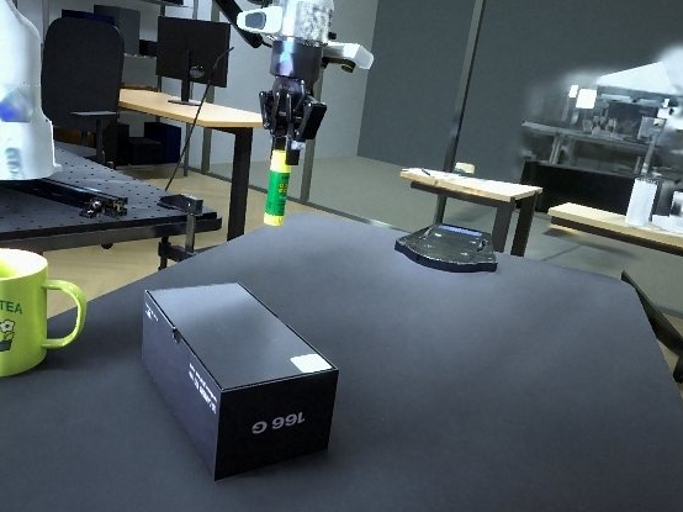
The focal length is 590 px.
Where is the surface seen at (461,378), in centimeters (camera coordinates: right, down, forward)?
(13.3, 13.4, 65.1)

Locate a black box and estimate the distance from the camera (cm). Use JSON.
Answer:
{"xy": [278, 436], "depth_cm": 46.4}

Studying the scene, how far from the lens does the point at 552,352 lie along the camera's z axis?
29.49 inches

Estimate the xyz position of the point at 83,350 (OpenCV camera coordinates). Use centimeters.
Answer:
(-26.1, 9.6, 60.3)

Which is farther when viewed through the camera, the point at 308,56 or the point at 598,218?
the point at 598,218

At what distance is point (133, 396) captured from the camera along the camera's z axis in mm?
537

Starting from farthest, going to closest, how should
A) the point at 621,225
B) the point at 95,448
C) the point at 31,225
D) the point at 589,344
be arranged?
the point at 621,225 → the point at 31,225 → the point at 589,344 → the point at 95,448

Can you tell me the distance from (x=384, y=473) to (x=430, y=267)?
1.889 feet

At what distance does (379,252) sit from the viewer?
42.24 inches

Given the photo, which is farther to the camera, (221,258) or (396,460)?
(221,258)

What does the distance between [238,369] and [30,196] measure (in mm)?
740

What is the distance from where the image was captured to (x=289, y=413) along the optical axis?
0.46 meters

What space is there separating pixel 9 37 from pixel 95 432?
2.121 ft

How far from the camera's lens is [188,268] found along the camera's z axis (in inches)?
34.11

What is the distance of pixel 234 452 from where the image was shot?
0.45 meters

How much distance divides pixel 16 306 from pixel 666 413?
0.66m

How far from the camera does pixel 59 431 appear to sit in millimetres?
478

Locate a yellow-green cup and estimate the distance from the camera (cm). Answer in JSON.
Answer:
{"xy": [9, 294], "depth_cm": 51.8}

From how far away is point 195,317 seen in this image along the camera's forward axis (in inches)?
21.04
